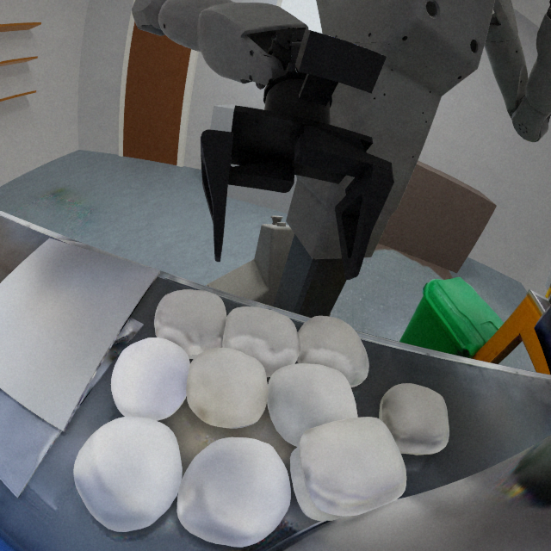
Prompt: depth of point (201, 404)
[cm]
Response: 22.4

Prompt: How far away from the viewer does the wrapped rice cake @ (225, 391) sit? [cm]
Response: 23.4

Prompt: Next, the distance between the light grey sheet @ (74, 300) and the wrapped rice cake @ (225, 391). [cm]
Response: 24.8

